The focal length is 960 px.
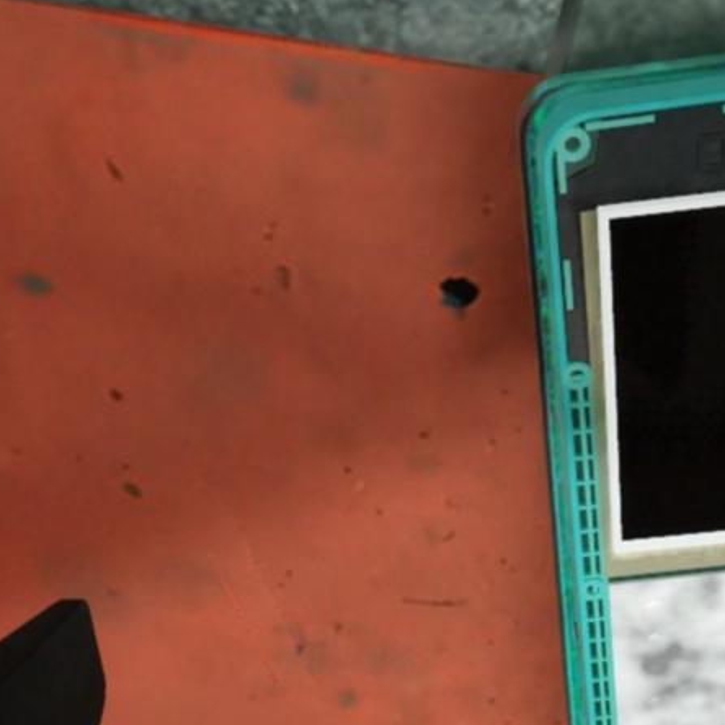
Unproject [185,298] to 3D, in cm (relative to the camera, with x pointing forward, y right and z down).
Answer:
(14.3, -2.6, -1.0)

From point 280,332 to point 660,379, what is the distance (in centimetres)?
5.6

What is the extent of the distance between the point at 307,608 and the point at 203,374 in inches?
1.96

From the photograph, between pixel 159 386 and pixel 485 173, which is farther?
pixel 159 386

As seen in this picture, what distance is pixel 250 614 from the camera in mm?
174

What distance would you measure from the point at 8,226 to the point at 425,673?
0.349 feet

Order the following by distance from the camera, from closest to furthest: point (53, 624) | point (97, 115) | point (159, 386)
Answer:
point (53, 624) < point (97, 115) < point (159, 386)

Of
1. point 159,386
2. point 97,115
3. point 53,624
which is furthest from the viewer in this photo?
point 159,386

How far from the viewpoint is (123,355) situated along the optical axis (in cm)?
14.8

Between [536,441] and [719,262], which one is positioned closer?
[719,262]

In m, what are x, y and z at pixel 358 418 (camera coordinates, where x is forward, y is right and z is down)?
(0.152, -0.001, 0.009)

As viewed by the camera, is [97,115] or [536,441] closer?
[97,115]

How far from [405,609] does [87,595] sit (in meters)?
0.056

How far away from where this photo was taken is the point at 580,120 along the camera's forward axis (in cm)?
11.0

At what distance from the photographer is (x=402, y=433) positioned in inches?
6.02

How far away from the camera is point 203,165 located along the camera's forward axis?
13.2 cm

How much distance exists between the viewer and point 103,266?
0.141 metres

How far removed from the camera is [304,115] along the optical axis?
0.419 ft

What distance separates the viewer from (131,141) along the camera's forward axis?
13.1 centimetres

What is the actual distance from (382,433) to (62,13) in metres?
0.076

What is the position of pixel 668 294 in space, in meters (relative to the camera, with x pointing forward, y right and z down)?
(0.118, 0.038, -0.008)

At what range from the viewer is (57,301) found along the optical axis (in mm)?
144

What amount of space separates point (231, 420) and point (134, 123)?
4.9cm
